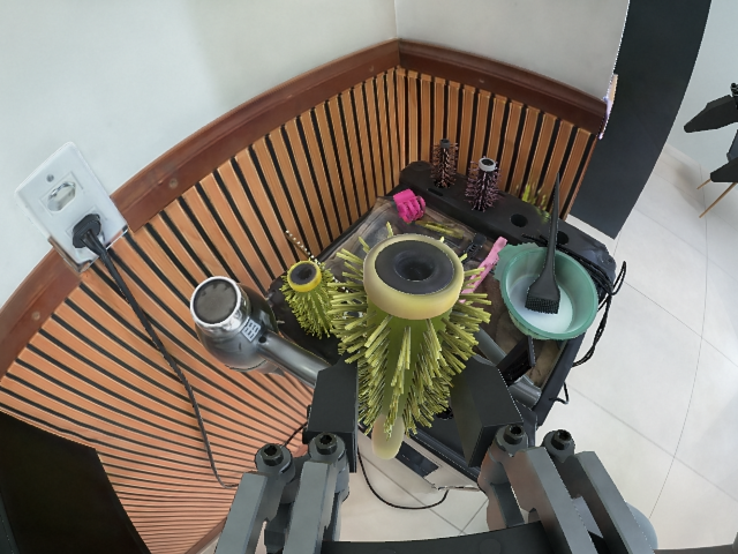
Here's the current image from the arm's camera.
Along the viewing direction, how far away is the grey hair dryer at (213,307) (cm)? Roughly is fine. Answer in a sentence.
From the lens, the grey hair dryer at (213,307) is about 28 cm away.
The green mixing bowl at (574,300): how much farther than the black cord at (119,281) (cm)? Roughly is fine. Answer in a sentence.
In this image, the green mixing bowl at (574,300) is behind the black cord at (119,281) by roughly 10 cm.
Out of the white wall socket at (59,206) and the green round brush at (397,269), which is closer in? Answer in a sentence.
Weighing the white wall socket at (59,206) against the green round brush at (397,269) for camera distance, the nearer is the green round brush.
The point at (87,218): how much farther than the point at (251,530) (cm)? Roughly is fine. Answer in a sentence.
The point at (87,218) sits deeper in the scene than the point at (251,530), by 19 cm.
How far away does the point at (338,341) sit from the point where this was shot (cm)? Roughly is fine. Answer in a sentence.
The distance between the lens and the point at (338,341) is 37 cm.
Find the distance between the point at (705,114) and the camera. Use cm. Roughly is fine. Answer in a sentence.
The camera sees the point at (705,114) at a depth of 15 cm.
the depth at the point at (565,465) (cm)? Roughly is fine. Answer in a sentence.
The z-distance from the camera to the point at (565,465) is 6 cm.
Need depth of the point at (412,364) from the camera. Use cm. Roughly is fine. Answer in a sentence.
By my estimate, the point at (412,364) is 11 cm from the camera.
